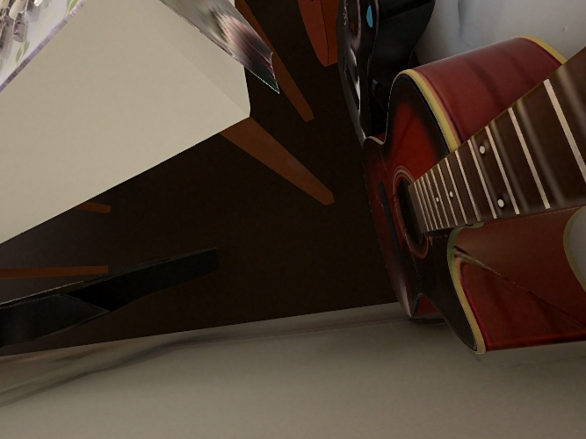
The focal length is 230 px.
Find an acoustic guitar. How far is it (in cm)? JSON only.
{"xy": [473, 211], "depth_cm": 15.7}
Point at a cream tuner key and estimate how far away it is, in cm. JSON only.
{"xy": [17, 13], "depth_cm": 18.1}
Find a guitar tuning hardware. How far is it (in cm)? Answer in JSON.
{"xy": [8, 32], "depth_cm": 19.1}
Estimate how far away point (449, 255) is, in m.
0.23
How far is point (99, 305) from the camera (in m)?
0.50
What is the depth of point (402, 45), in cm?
39.6
